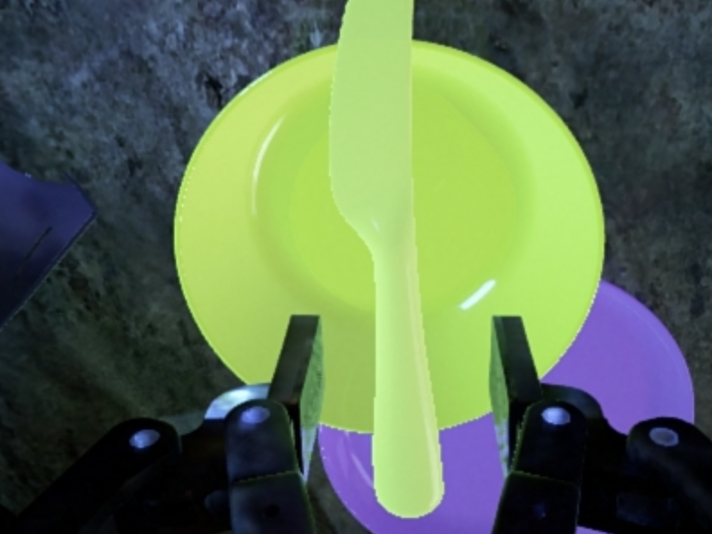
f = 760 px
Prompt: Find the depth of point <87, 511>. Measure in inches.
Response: 4.9

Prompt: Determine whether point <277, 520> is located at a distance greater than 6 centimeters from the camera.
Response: Yes

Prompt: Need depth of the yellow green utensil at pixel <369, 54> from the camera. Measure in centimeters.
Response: 18.6

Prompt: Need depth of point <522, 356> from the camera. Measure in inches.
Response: 6.4

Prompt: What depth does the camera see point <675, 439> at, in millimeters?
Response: 132

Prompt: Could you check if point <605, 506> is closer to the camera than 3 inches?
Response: No

